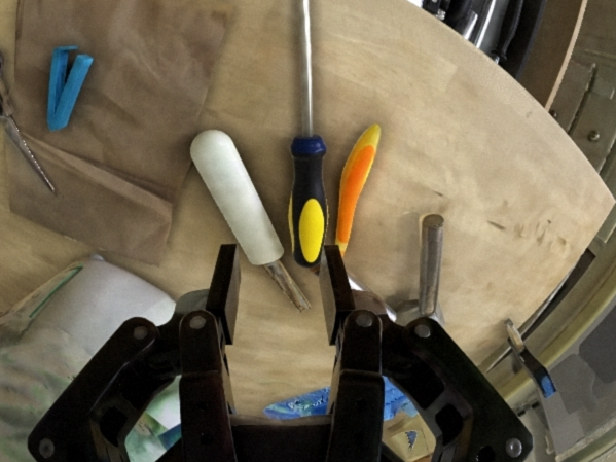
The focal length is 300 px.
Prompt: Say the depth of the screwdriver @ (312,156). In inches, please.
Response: 7.0 inches

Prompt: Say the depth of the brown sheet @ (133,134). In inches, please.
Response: 6.8 inches

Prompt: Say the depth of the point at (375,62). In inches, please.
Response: 6.7 inches

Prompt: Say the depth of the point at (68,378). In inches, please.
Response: 4.4 inches

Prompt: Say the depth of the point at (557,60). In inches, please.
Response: 10.3 inches

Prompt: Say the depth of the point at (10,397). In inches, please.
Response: 3.1 inches

